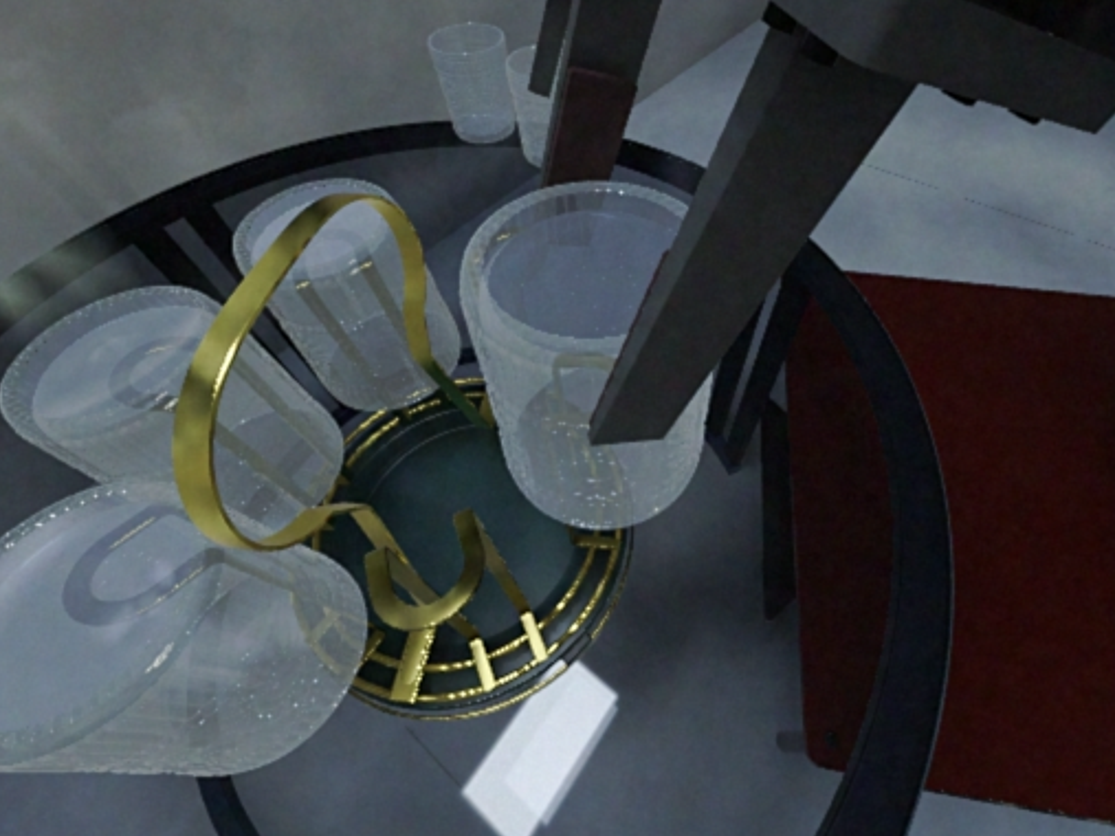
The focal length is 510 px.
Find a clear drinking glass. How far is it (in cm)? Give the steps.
Pixel: (104, 603)
Edge pixels: (132, 774), (138, 480)
Apparent size = sqrt((138 - 132)^2 + (774 - 480)^2) = 294 px
Real size ≈ 8.1 cm
Depth = focal length * real size / apparent size = 510 * 8.1 / 294 = 14.1 cm
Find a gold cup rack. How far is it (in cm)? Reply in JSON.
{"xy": [482, 564], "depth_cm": 14.6}
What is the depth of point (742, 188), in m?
0.072
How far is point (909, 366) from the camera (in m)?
0.608
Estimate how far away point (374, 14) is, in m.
0.814
